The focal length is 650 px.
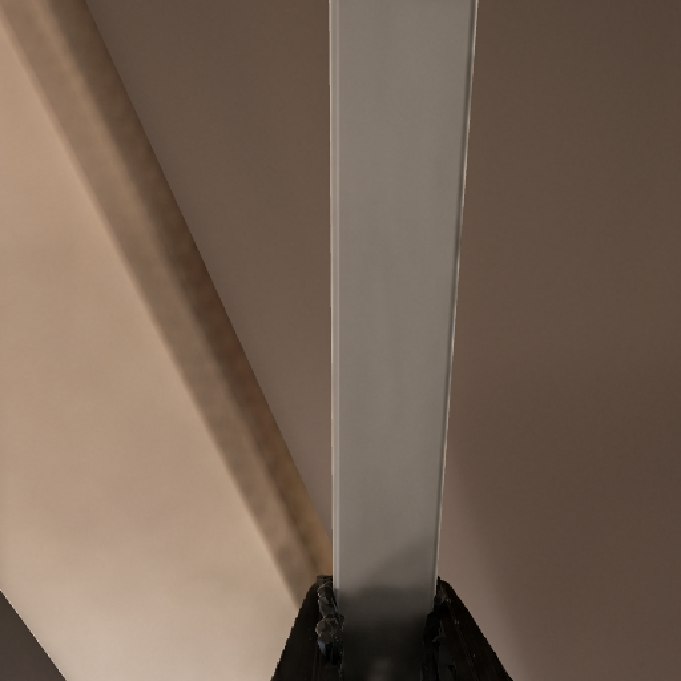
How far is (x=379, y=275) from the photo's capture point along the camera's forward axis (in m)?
0.065

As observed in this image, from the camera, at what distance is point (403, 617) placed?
82mm

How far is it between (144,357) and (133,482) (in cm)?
1.9

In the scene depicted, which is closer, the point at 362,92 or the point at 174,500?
the point at 362,92

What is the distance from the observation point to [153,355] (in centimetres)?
8.3

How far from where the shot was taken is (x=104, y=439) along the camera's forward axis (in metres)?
0.087

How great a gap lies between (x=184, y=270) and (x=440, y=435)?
3.9 cm

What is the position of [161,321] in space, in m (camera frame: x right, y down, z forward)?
(-0.022, -0.002, 0.082)

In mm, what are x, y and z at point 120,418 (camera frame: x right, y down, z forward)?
(-29, 10, 86)

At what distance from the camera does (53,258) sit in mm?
78

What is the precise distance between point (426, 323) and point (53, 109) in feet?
0.155

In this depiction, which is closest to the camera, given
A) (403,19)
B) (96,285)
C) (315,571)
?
(403,19)

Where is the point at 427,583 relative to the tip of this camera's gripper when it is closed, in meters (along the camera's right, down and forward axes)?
(0.005, -0.009, -0.015)

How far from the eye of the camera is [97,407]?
8.5 centimetres

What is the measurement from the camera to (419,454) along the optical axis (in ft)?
0.240

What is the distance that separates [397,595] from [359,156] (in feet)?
0.174

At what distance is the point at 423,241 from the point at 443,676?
4.8 centimetres

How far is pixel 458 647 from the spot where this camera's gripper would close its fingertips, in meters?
0.022

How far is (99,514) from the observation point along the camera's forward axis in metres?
0.092

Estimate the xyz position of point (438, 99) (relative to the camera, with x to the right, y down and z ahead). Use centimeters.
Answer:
(0.9, -2.2, 5.9)

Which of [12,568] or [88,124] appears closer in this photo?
[88,124]

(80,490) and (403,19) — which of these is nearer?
(403,19)

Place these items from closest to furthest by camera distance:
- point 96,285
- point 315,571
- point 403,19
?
1. point 403,19
2. point 96,285
3. point 315,571

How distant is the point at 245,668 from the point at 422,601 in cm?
3.9

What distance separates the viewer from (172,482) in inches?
3.55
